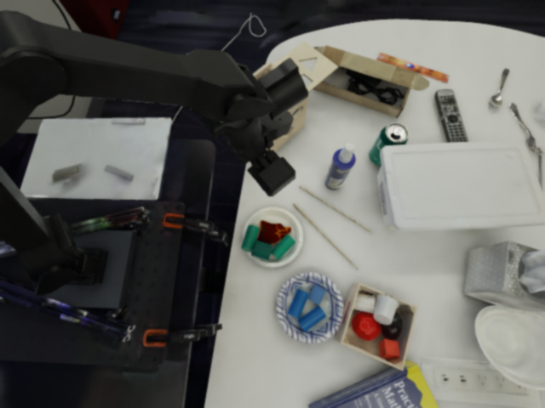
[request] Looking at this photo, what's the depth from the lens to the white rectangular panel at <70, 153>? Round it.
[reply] 0.63 m
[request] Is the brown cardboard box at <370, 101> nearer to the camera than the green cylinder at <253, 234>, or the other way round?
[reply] The green cylinder
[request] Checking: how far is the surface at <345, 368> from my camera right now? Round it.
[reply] 0.63 m
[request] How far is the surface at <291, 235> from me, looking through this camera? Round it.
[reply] 0.72 m
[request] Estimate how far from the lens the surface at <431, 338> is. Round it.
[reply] 0.64 m
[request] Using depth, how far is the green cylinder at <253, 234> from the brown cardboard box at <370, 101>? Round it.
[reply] 0.50 m
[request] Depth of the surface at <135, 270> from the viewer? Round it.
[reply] 0.55 m
